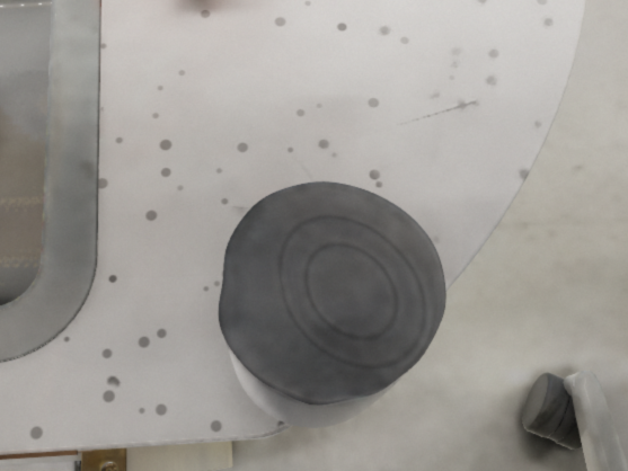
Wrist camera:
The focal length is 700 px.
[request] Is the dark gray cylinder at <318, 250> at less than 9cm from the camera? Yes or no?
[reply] No.
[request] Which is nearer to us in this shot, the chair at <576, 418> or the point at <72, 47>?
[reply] The point at <72, 47>.
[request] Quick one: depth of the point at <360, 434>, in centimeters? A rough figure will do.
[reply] 73cm.
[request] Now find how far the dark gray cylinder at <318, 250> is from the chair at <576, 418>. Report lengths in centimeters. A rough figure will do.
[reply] 61cm.
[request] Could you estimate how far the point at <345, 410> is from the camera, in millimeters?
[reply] 140mm.
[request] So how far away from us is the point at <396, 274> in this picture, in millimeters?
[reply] 133mm.
